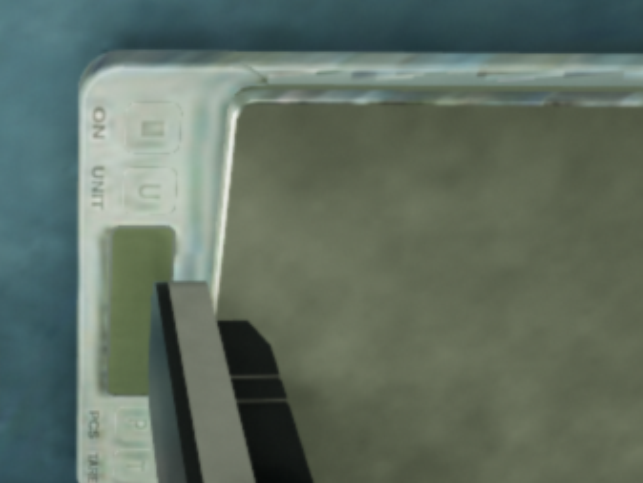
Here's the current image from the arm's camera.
Operator: distance camera pixel (60, 195)
Robot: 17.0 centimetres
Operator: Where along the depth axis is pixel (575, 428), counting from the camera?
Robot: 20.3 centimetres
Operator: Can you tell if pixel (212, 455) is closer to the camera than pixel (325, 340)?
Robot: yes
Operator: What's the z-distance of pixel (554, 125) from the camera?
Robot: 16.3 centimetres
Operator: Please tell me the depth of pixel (340, 300) as seen from the camera.
Robot: 17.3 centimetres
Operator: Distance, pixel (554, 125) to pixel (325, 340)?
Robot: 5.4 centimetres
Operator: Tell me the distance between the camera and pixel (357, 371).
Robot: 18.3 centimetres
